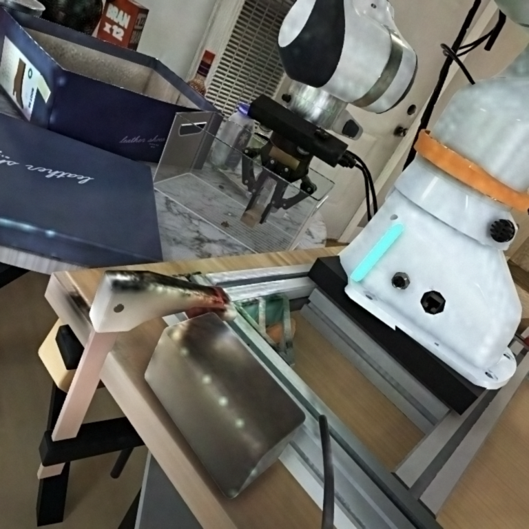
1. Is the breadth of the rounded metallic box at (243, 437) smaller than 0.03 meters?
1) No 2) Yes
1)
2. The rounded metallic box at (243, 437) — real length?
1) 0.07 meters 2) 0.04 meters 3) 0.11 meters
3)
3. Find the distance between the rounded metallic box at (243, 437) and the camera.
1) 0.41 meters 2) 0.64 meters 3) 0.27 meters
3)
